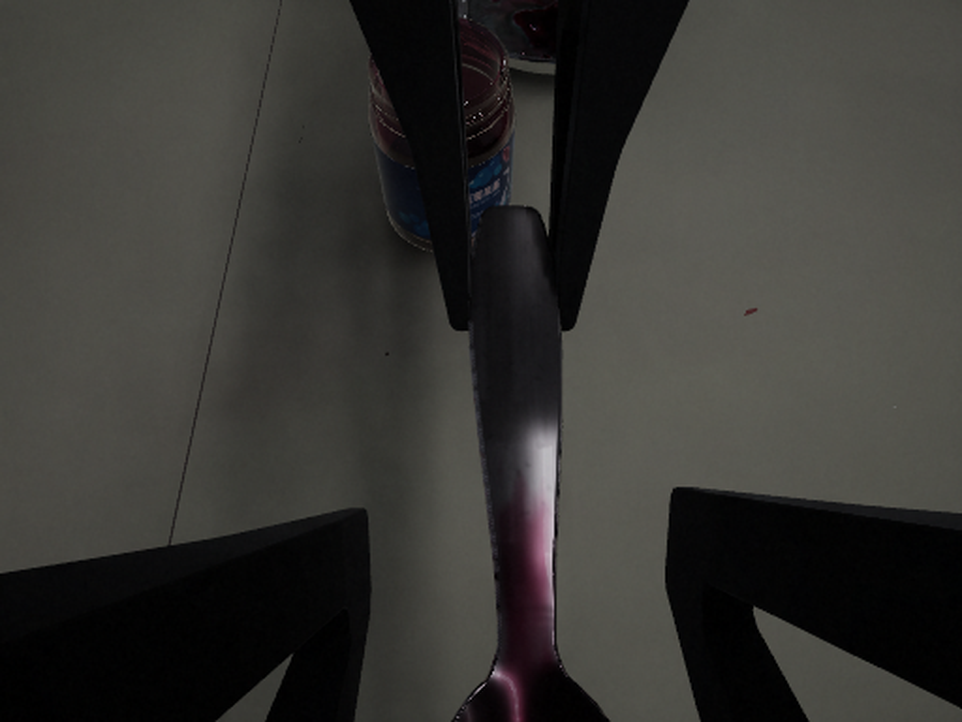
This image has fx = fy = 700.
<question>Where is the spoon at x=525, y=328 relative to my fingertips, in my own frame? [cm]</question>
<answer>You'd move 0.3 cm to the right, 2.2 cm up and 3.9 cm forward.</answer>
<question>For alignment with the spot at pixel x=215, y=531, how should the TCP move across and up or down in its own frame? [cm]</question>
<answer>To line the gripper up with the spot at pixel x=215, y=531 in its own frame, it should move 10.3 cm to the left and 7.7 cm down.</answer>
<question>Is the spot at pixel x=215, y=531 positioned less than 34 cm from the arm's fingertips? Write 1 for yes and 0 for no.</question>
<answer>1</answer>
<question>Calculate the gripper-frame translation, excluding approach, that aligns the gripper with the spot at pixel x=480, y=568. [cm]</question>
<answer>Go 0.5 cm to the left and 8.7 cm down.</answer>
